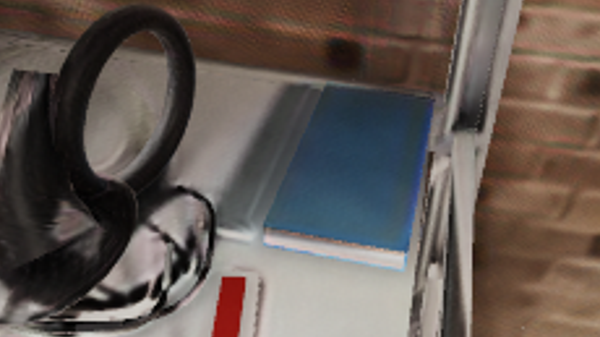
Estimate depth: the blue book at [337, 178]. No need to be exact.
Approximately 20 in.

Say which is nearer to the lens: the black looped gadget at [24, 231] or pixel [439, 259].
The black looped gadget at [24, 231].

Give me the range from the camera to pixel [116, 327]. No need to be exact.
Approximately 16 in.

